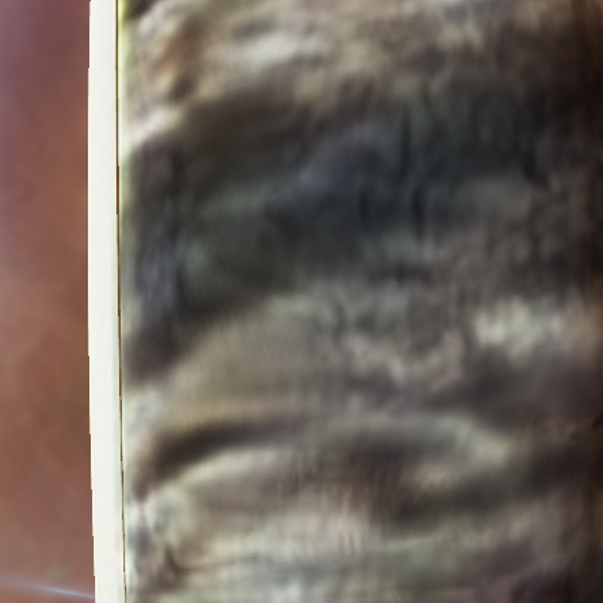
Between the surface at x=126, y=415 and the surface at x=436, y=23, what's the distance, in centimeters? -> The 3D distance between the surface at x=126, y=415 and the surface at x=436, y=23 comes to 6.7 cm.
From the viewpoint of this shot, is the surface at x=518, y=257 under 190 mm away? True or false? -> true
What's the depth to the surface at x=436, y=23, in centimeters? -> The surface at x=436, y=23 is at a depth of 15.3 cm.
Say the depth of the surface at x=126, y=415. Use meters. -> Relative to the camera, the surface at x=126, y=415 sits at a depth of 0.150 m.
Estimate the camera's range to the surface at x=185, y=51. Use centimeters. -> From the viewpoint of this photo, the surface at x=185, y=51 is 15.7 cm away.
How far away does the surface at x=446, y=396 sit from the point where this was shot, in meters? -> Along the camera's viewing axis, the surface at x=446, y=396 is 0.144 m out.
